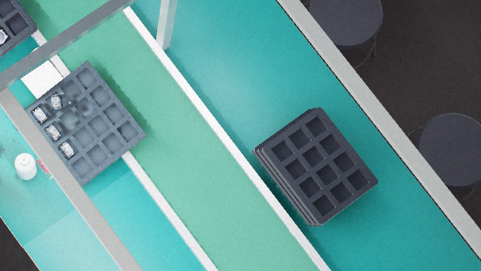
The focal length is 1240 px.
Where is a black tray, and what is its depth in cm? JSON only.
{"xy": [87, 115], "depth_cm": 451.1}
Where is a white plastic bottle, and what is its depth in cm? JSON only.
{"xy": [24, 170], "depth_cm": 436.5}
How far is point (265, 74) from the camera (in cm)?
465.3
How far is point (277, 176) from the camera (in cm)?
450.1
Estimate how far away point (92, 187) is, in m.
4.499
